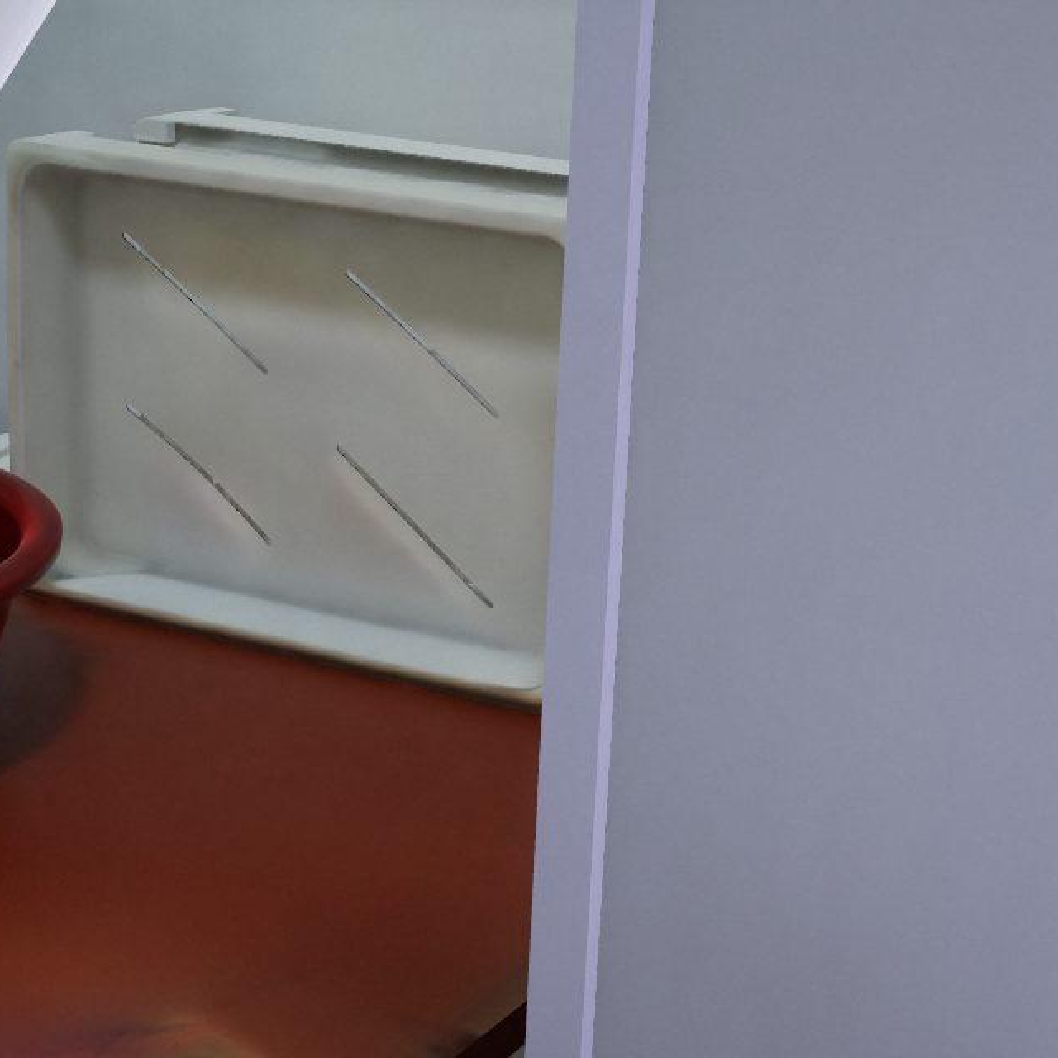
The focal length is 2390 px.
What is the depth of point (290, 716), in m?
1.361
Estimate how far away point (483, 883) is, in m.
1.172
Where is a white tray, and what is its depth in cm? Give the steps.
Position in the image: (154, 338)
Edges: (242, 646), (313, 167)
Apparent span = sqrt((313 - 242)^2 + (646 - 167)^2) = 484 px
Physical span ≈ 30.0 cm
Depth = focal length * physical span / apparent span = 2390 * 30.0 / 484 = 148.1 cm
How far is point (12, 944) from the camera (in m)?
1.083
